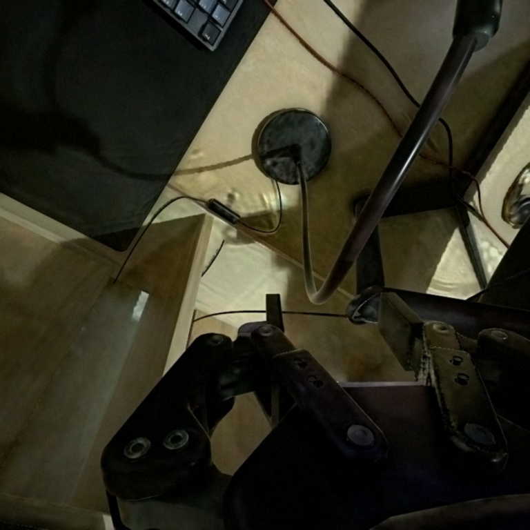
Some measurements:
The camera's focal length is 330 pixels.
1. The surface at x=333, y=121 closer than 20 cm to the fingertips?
no
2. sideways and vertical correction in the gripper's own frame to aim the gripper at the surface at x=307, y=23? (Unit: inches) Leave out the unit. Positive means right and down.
(1.0, -9.9)
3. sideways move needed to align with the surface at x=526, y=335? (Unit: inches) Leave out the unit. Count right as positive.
8.9
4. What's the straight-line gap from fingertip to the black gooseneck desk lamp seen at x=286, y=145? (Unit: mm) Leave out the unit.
408
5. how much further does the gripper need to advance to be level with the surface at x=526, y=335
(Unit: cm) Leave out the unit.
13.1
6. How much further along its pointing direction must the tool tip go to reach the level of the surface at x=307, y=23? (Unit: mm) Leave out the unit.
364
